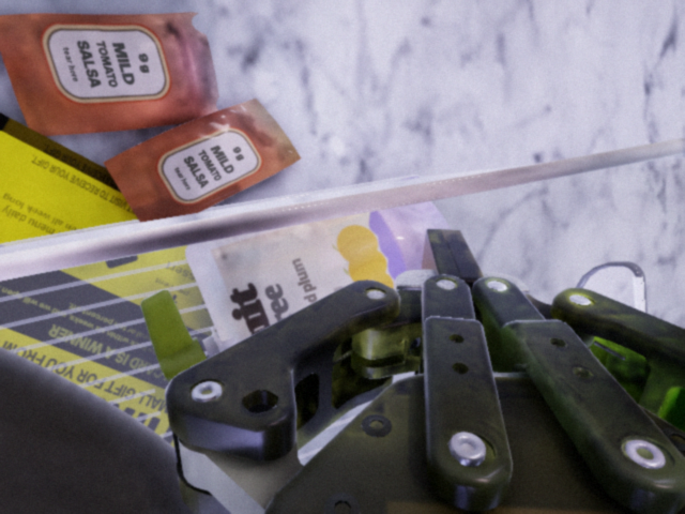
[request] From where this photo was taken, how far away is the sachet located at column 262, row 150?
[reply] About 20.2 cm.
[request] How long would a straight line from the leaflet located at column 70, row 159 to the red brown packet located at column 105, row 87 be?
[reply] About 2.9 cm.
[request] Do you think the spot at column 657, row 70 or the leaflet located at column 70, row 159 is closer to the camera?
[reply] The leaflet located at column 70, row 159.
